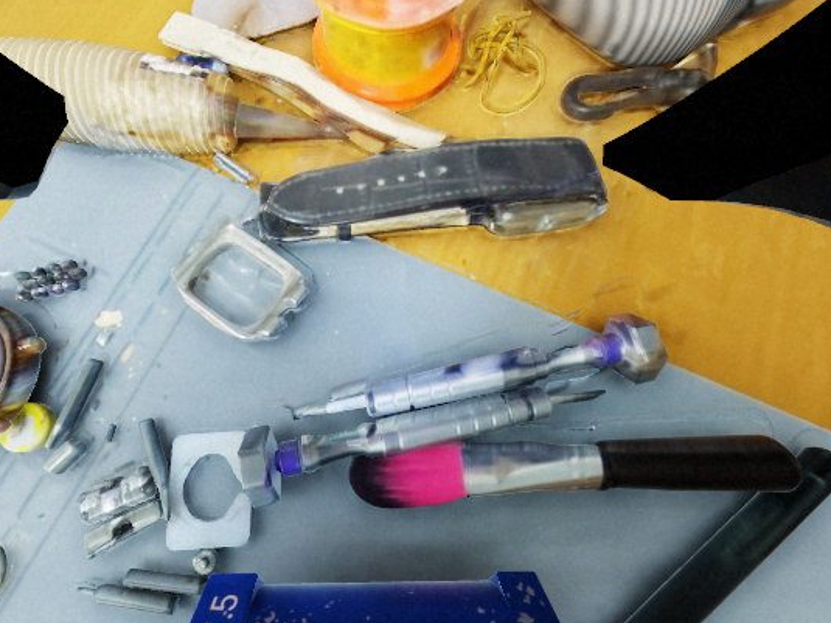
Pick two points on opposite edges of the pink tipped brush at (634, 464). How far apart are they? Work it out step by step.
Real size ≈ 12.2 cm
Edges: (347, 477), (796, 458)
Size in pixels = √((796 − 347)² + (477 − 458)²) = 449 px
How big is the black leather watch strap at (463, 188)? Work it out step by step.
Real size ≈ 11.4 cm
Edges: (259, 196), (604, 183)
Size in pixels = √((604 − 259)² + (196 − 183)²) = 345 px
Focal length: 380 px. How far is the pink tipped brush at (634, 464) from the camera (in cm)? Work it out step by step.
Depth = focal length × real size / size in pixels = 380 × 12.2 / 449 = 10.3 cm
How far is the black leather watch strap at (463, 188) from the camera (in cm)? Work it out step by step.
Depth = focal length × real size / size in pixels = 380 × 11.4 / 345 = 12.6 cm
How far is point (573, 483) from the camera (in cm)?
10.5
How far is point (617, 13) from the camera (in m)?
0.136
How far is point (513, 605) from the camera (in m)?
0.076
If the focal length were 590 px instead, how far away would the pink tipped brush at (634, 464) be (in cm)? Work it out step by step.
Depth = focal length × real size / size in pixels = 590 × 12.2 / 449 = 16.0 cm
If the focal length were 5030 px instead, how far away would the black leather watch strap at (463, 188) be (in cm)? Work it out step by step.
Depth = focal length × real size / size in pixels = 5030 × 11.4 / 345 = 166.2 cm
